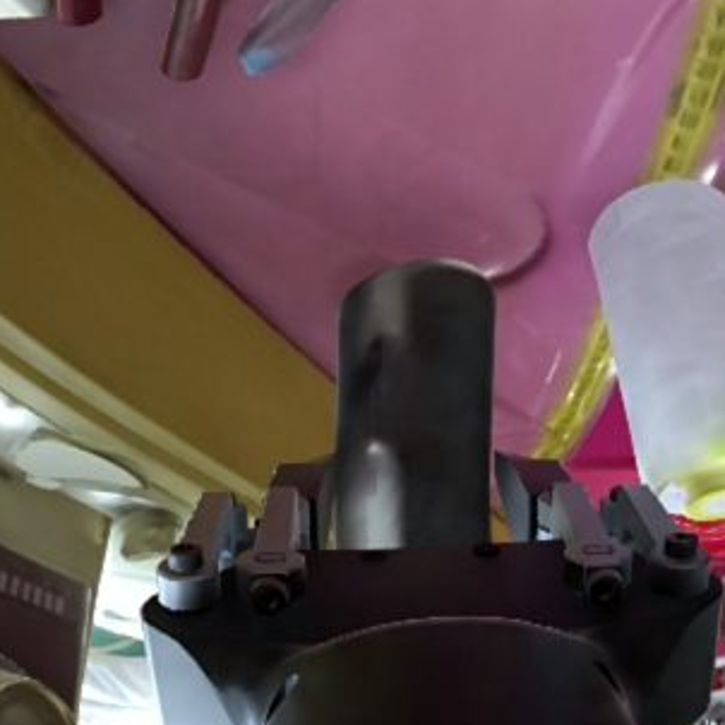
Which of the spot at pixel (670, 704) or the white thread cone located at (670, 354) is the shorter distance from the camera? Use a full sentence.
Between the spot at pixel (670, 704) and the white thread cone located at (670, 354), the lens is nearest to the spot at pixel (670, 704).

What's the camera's distance to the black thread cone located at (447, 358)? Measure in cm. Use a full sentence.
The black thread cone located at (447, 358) sits 22.4 centimetres from the camera.

How distant is the black thread cone located at (447, 358) from the white thread cone located at (670, 354)? Measure in cm. Use a full sentence.
The white thread cone located at (670, 354) and the black thread cone located at (447, 358) are 6.5 centimetres apart.

The spot at pixel (418, 346) vs the spot at pixel (394, 642), which is nearer the lens? Use a full sentence.
Of the spot at pixel (418, 346) and the spot at pixel (394, 642), the lower depth value goes to the spot at pixel (394, 642).

What distance is the spot at pixel (3, 510) from the camera at? Measure in cm. Use a full sentence.
From the lens, the spot at pixel (3, 510) is about 25.7 centimetres away.

Given the spot at pixel (20, 562) and the spot at pixel (589, 603), return the one closer to the camera. Use a full sentence.
Between the spot at pixel (20, 562) and the spot at pixel (589, 603), the one more in the foreground is the spot at pixel (589, 603).

